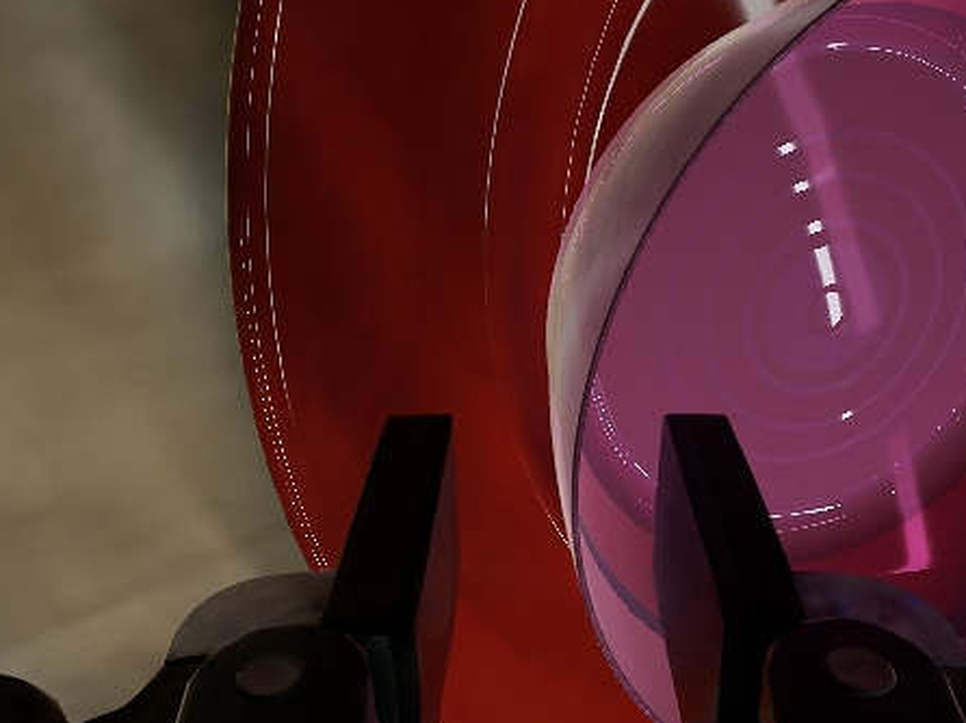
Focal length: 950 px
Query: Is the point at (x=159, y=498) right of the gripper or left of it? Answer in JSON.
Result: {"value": "left"}
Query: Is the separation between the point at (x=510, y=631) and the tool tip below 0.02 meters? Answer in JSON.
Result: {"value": false}
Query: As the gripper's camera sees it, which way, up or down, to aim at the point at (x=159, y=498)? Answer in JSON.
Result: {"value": "down"}
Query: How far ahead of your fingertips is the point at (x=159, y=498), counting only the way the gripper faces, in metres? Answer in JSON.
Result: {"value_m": 0.032}
